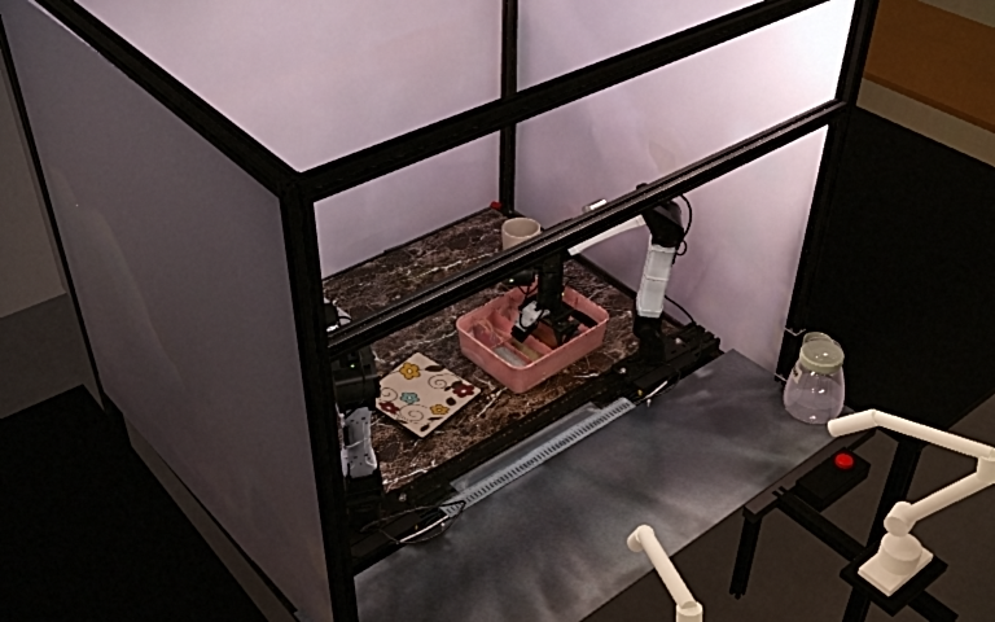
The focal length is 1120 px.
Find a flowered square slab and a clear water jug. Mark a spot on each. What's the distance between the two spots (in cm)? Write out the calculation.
Flowered square slab: pixel (423, 397), depth ≈ 249.6 cm
Clear water jug: pixel (827, 390), depth ≈ 238.2 cm
Offset across the image ≈ 87.0 cm
Depth offset = 249.6 − 238.2 = 11.4 cm
Total distance = √(offset across the image² + depth offset²) = √(87.0² + 11.4²) = 87.7 cm
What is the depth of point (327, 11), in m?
2.503
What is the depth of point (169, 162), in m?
1.662
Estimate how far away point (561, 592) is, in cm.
207.0
